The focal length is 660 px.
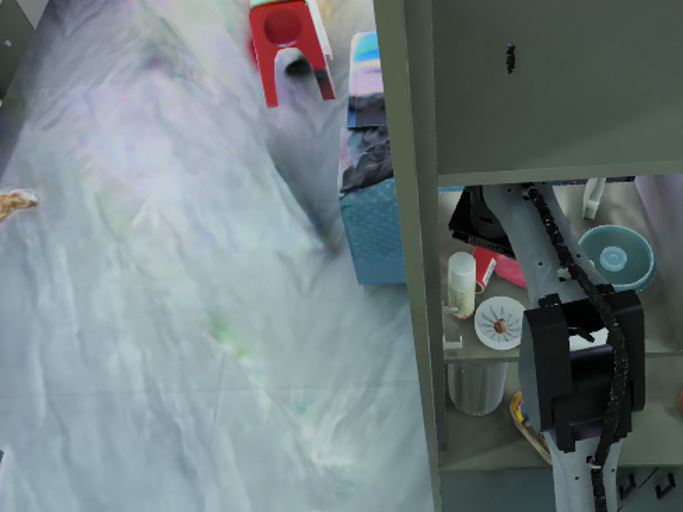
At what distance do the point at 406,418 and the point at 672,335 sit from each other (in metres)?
1.41

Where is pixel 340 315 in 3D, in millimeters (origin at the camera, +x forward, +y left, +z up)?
(2401, -3, -217)

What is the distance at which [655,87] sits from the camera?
1.863 ft

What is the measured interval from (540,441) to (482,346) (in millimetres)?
416

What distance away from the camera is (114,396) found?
2360 mm

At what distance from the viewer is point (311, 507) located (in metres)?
2.04

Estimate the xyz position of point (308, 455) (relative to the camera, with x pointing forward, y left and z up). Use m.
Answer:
(2.135, 0.102, -0.646)

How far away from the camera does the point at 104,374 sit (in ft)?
7.92

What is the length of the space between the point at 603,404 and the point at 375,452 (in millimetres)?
1654

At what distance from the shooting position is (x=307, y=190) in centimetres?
274.9

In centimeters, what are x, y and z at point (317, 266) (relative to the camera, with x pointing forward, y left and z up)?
(253.4, 8.8, -4.0)

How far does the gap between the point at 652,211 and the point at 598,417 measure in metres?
0.45

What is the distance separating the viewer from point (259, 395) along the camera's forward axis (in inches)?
89.66

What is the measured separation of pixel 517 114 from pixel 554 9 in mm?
150

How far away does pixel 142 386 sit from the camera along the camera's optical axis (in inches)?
93.08

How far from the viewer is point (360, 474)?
6.806ft

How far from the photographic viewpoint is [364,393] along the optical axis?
2221 mm
